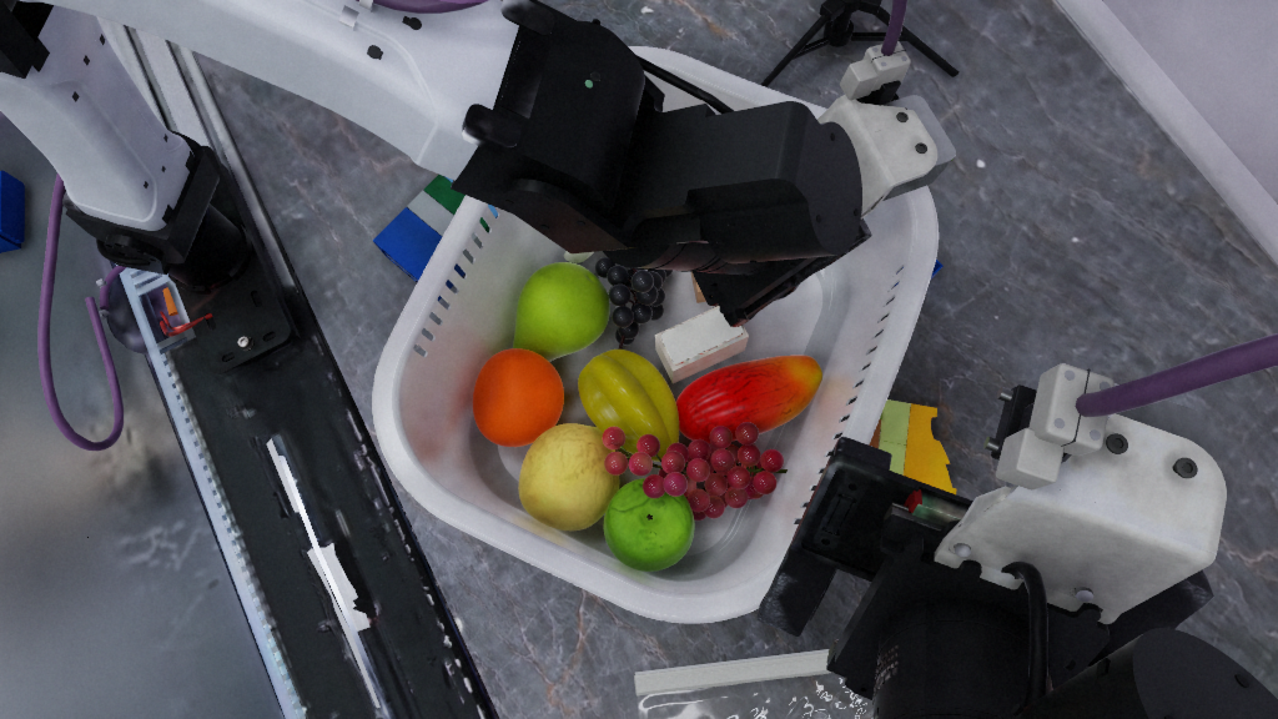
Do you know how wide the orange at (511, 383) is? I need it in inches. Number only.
2.7

